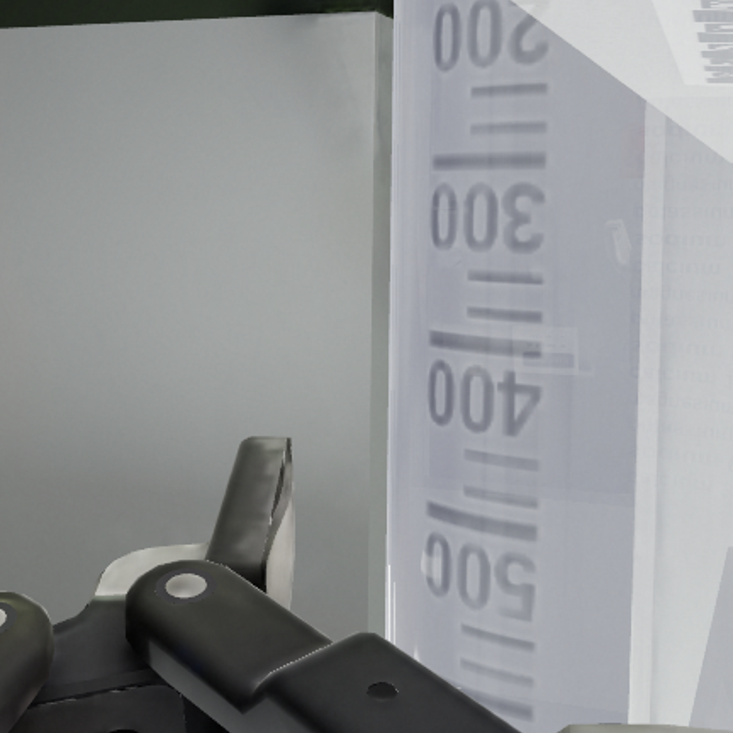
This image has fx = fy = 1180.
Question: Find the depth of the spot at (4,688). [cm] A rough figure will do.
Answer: About 10 centimeters.

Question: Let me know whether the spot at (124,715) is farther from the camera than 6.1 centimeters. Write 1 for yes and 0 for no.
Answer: 1

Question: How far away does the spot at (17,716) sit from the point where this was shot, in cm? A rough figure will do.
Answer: About 11 centimeters.

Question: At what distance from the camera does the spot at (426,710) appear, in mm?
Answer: About 93 millimeters.

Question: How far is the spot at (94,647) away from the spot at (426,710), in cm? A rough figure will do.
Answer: About 4 centimeters.

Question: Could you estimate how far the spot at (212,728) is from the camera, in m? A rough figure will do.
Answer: About 0.12 meters.

